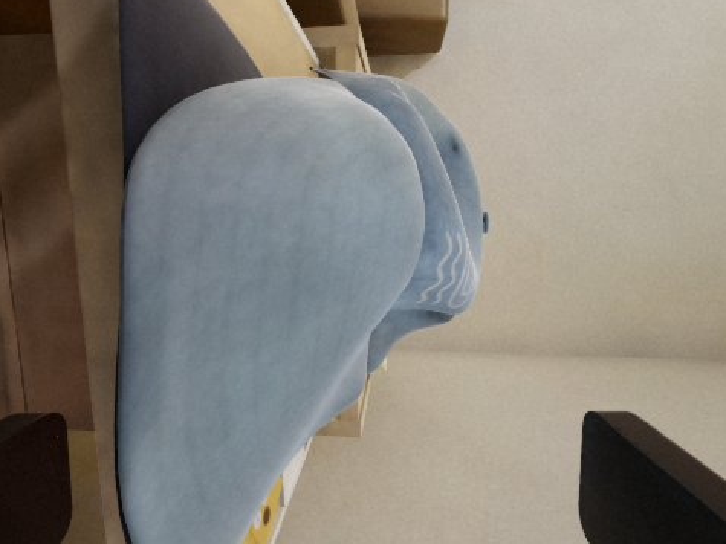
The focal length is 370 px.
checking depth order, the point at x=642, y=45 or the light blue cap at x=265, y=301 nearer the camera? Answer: The light blue cap at x=265, y=301.
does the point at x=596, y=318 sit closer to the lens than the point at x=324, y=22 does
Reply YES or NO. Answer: NO.
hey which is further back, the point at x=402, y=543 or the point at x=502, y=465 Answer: The point at x=502, y=465.
